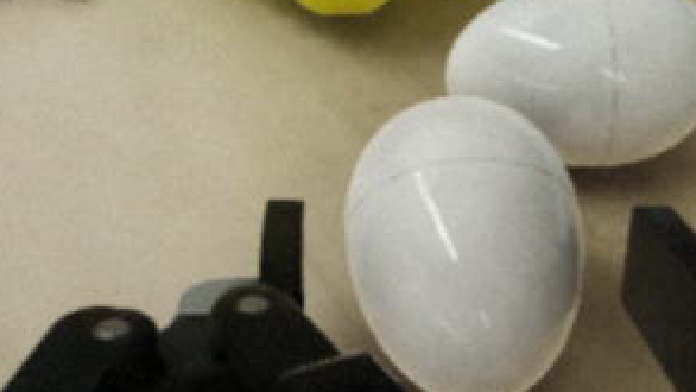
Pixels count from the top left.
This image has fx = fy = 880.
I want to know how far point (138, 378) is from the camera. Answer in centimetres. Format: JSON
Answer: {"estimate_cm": 11.5}
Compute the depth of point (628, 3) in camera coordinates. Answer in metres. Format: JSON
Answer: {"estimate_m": 0.187}
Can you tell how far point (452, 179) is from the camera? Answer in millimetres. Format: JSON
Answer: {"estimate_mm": 152}
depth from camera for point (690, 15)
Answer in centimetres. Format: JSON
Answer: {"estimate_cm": 19.0}
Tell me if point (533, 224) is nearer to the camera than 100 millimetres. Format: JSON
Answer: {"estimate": false}
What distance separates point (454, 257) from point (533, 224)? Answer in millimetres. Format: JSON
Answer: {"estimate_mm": 15}
